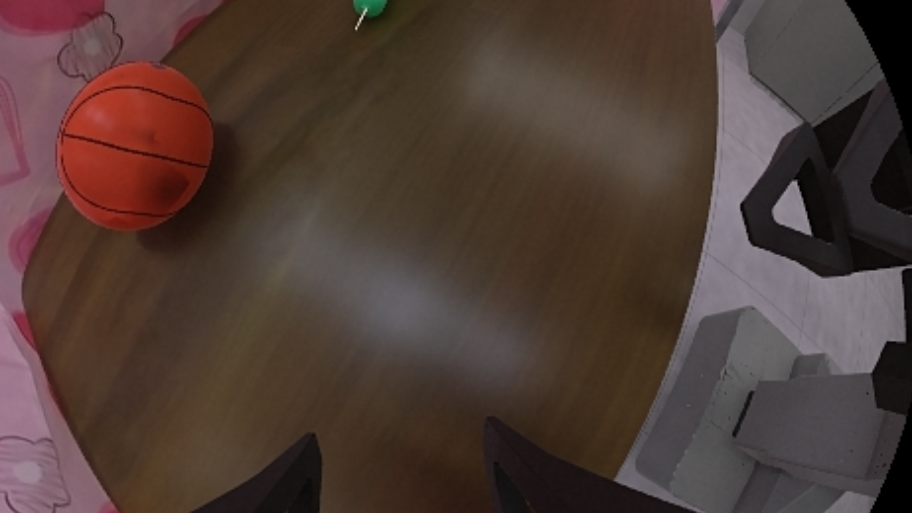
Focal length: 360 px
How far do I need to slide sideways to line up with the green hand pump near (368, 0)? left: 2.4 cm
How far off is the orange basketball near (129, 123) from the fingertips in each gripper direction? left: 15.8 cm / up: 12.2 cm / forward: 9.3 cm
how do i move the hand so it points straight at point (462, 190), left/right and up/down right: 4.4 cm / up: 6.7 cm
